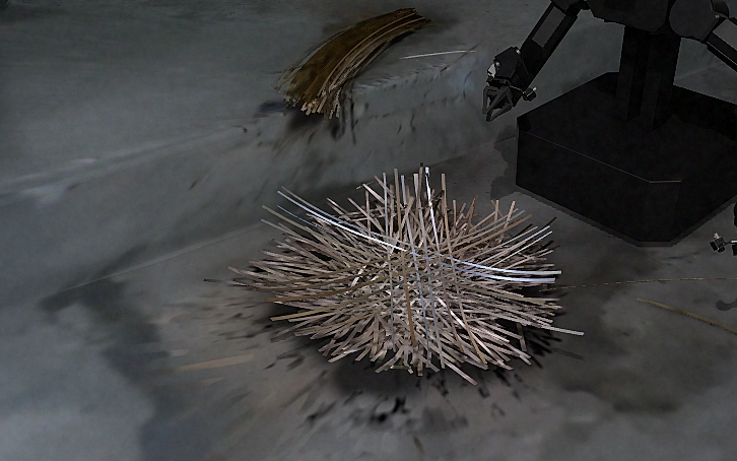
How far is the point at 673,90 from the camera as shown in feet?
9.54

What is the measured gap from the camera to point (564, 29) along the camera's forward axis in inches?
102.98

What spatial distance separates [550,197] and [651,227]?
0.36m

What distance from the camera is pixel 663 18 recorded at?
2.35 metres

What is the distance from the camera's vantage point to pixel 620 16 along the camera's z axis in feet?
8.04

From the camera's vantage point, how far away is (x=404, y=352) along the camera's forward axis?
2.08m

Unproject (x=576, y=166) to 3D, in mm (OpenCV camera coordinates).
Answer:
(639, -198, 2615)

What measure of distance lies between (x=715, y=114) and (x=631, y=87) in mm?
308

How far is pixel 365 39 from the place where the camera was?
3.04m

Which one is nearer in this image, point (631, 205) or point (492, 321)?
point (492, 321)

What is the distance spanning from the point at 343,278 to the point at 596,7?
108.9 cm

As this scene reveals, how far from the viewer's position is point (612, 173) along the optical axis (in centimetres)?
251.7

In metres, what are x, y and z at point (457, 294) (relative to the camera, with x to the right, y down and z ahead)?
(0.241, 0.175, 2.282)

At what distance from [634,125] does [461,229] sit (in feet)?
2.26

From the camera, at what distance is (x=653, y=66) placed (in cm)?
257.9

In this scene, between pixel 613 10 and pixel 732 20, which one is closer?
pixel 732 20
